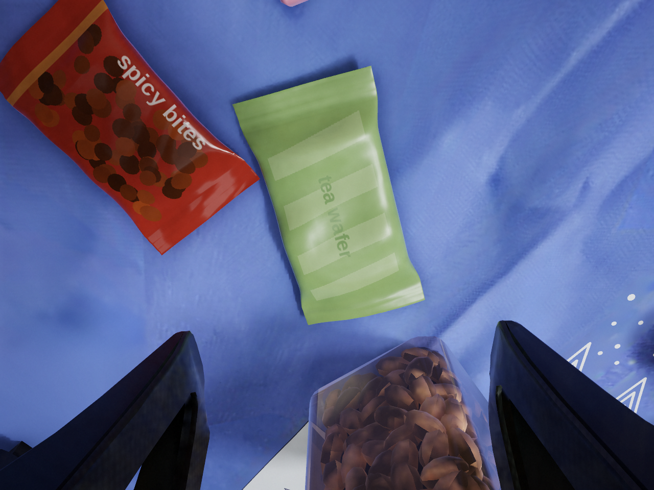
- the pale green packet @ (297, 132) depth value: 19.0 cm
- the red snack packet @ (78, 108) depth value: 18.3 cm
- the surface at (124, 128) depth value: 18.6 cm
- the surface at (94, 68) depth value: 17.6 cm
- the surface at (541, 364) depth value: 8.1 cm
